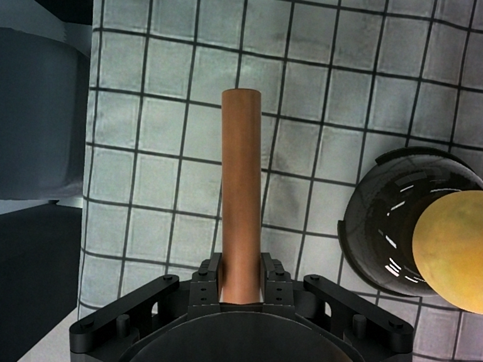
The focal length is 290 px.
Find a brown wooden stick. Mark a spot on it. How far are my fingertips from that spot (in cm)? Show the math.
Where the fingertips would meet: pixel (241, 269), depth ≈ 19.8 cm
Brown wooden stick: pixel (248, 210), depth ≈ 18.1 cm
Forward = object depth - fingertip depth = 18.1 - 19.8 = -1.7 cm
Right of the fingertips ≈ 0.5 cm
Down from the fingertips ≈ -4.3 cm
Distance = √(forward² + right² + down²) = √((-1.7)² + 0.5² + (-4.3)²) = 4.7 cm
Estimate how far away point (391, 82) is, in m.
0.242
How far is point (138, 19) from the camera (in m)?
0.233
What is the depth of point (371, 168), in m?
0.244
